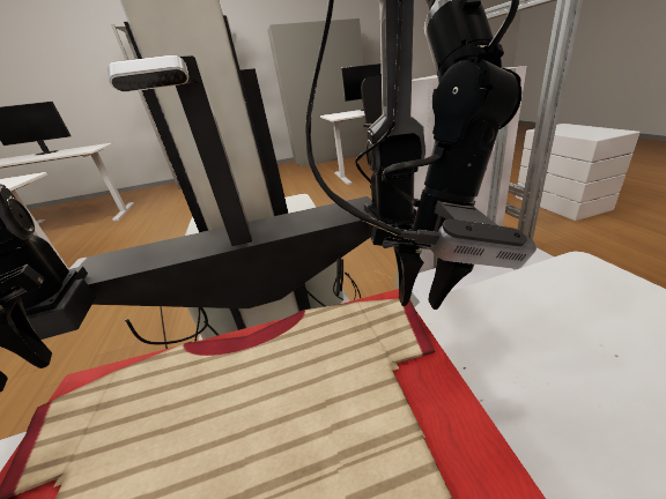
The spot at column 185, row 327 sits 180.3 cm from the camera.
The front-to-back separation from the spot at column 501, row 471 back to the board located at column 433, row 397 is 6.3 cm.
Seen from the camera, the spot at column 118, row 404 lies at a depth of 34.5 cm.
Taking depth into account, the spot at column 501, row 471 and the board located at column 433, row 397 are 7.7 cm apart.
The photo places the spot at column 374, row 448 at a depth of 25.8 cm.
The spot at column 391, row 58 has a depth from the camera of 44.9 cm.
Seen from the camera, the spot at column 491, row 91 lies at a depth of 25.0 cm.
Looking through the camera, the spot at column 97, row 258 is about 66.4 cm away.
